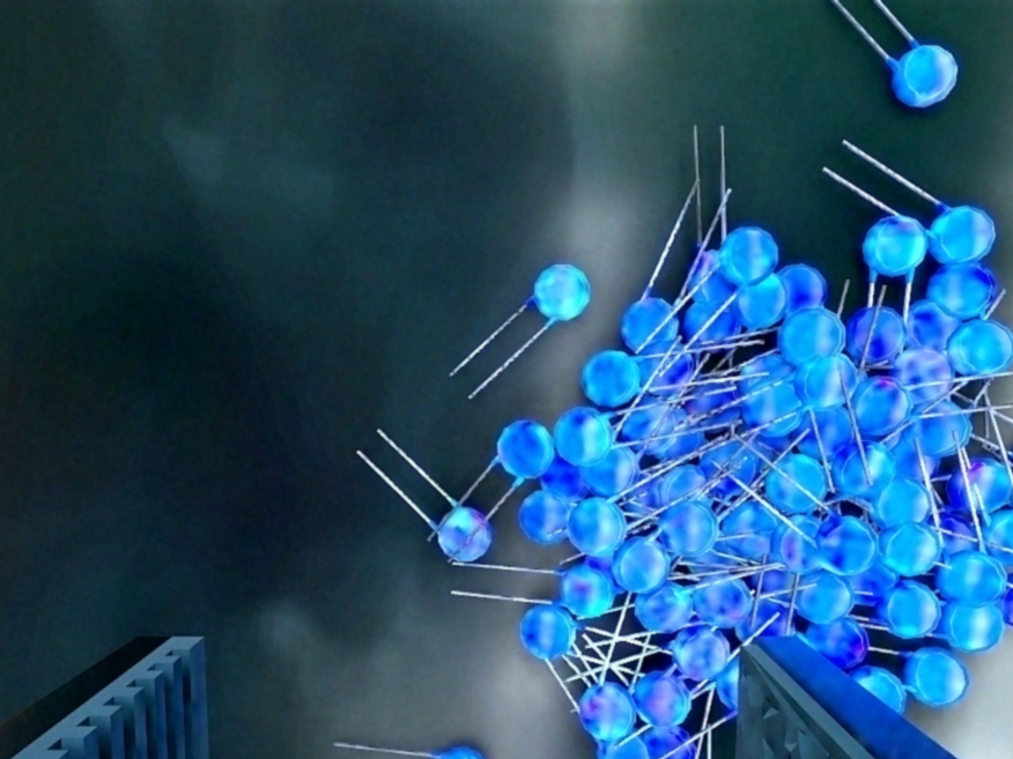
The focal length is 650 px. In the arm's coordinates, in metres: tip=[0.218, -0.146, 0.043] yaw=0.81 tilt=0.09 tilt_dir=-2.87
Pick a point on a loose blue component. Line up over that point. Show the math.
Loose blue component: at (911, 73)
Going straight down, the gripper lands at: (505, 583)
Error right in the image ≈ 0.090 m
Error up in the image ≈ 0.114 m
Image right, in the arm's axes = (cos(yaw), sin(yaw)) = (cos(0.81), sin(0.81)) = (0.689, 0.724)
Image up, in the arm's axes = (-sin(yaw), cos(yaw)) = (-0.724, 0.689)
Move = error right × image right + error up × image up = 0.090 × (0.689, 0.724) + 0.114 × (-0.724, 0.689) = (-0.021, 0.144) m
New position = tip + move = (0.218, -0.146) + (-0.021, 0.144) = (0.197, -0.002) m
Distance to move = √((-0.021)² + 0.144²) = 0.146 m
Lined up to begin with (within 0.02 m)? 0.146 ≥ 0.02, so no
